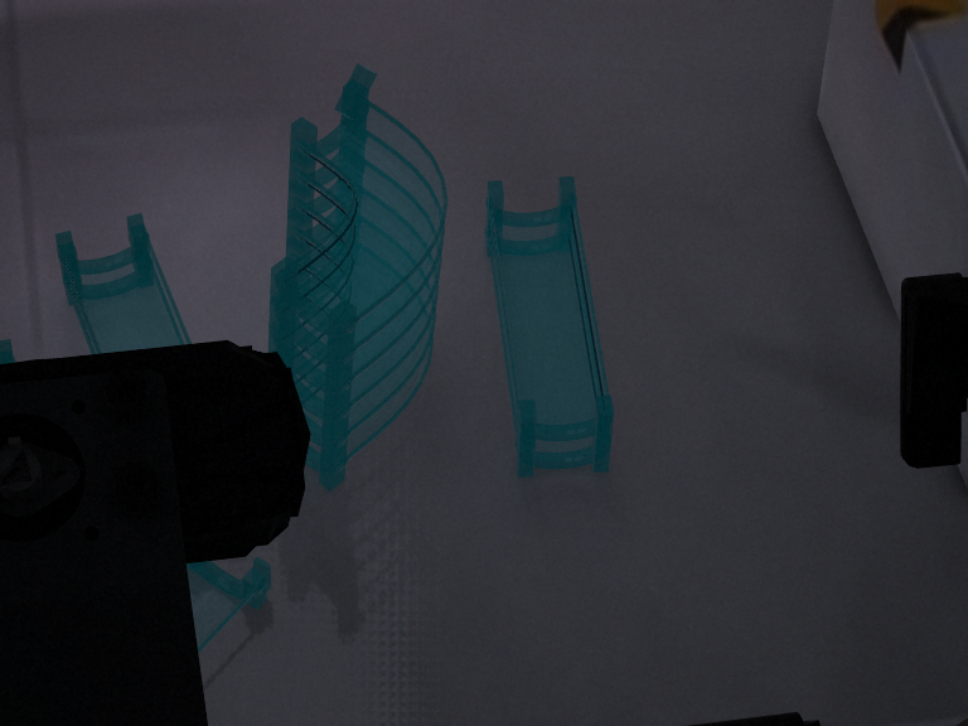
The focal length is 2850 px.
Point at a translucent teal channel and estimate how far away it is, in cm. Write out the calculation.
Pixel: (131, 311)
Opposite edges: (78, 306), (162, 273)
Apparent span = √((162 − 78)² + (306 − 273)²) = 90 px
Physical span ≈ 4.1 cm
Distance = focal length × physical span ÷ apparent span = 2850 × 4.1 ÷ 90 = 129.8 cm
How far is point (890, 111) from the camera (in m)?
1.274
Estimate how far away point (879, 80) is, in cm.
128.4
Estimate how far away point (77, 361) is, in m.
0.471
